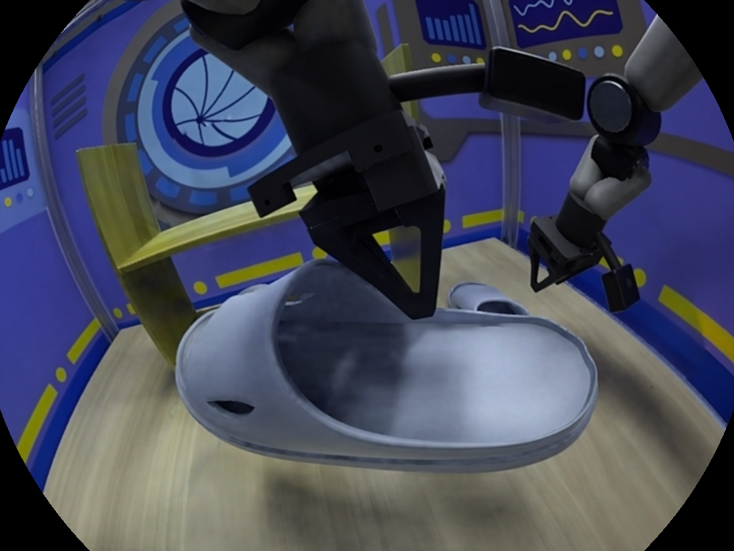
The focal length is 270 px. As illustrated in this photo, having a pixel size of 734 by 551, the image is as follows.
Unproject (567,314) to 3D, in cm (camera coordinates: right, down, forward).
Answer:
(35.6, 6.9, 38.3)

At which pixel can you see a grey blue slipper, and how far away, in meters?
(357, 394), 0.126 meters

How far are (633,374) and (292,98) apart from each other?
0.501 metres

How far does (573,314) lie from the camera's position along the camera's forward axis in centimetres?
37.9

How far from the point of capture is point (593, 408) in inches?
3.22

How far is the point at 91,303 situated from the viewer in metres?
0.470

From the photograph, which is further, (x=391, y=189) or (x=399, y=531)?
(x=399, y=531)

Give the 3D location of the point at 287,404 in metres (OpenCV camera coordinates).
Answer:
(-0.030, 0.048, 0.089)

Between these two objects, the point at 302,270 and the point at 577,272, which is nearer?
the point at 302,270

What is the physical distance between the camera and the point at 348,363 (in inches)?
5.80

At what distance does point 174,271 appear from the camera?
404mm

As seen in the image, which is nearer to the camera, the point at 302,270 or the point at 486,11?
the point at 302,270

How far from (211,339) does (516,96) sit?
188 mm

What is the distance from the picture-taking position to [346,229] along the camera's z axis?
12.6 centimetres

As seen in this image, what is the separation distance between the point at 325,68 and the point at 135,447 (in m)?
0.522

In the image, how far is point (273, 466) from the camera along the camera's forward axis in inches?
9.82

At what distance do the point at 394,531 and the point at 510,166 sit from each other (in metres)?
0.750

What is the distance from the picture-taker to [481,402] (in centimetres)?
10.5
